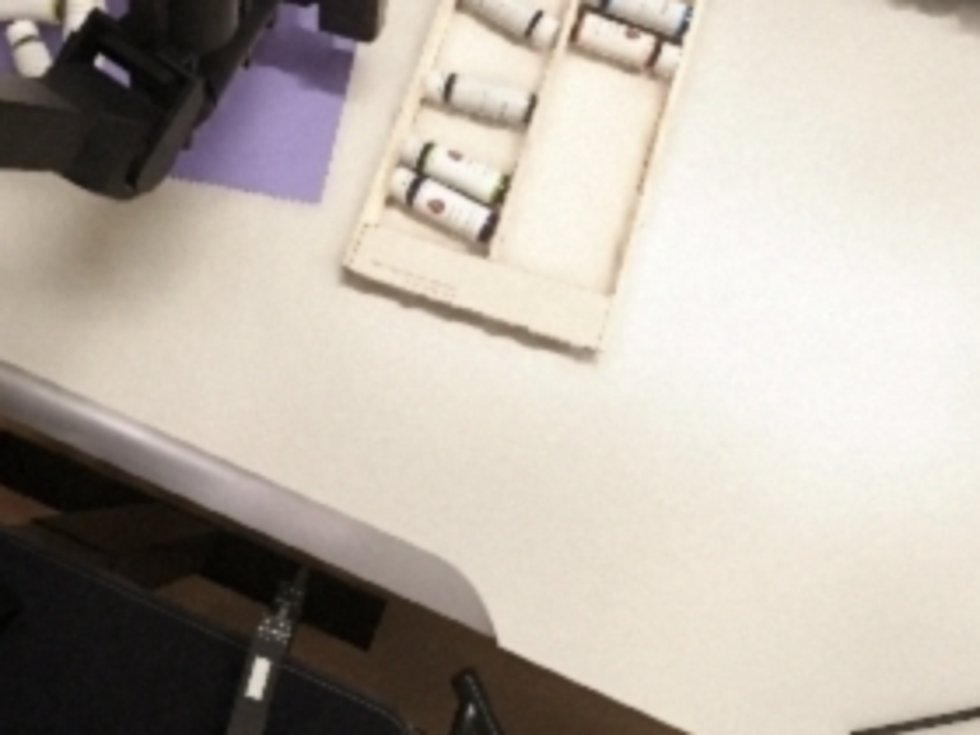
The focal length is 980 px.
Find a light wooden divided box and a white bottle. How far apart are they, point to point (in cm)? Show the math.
Light wooden divided box: pixel (596, 99), depth ≈ 71.1 cm
White bottle: pixel (638, 1), depth ≈ 70.2 cm
Difference in the image plane ≈ 7.4 cm
Depth difference = 71.1 - 70.2 = 0.9 cm
Straight-line distance = sqrt(difference in the image plane^2 + depth difference^2) = sqrt(7.4^2 + 0.9^2) = 7.5 cm
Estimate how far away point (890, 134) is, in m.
0.697
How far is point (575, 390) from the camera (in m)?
0.666
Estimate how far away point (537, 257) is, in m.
0.686
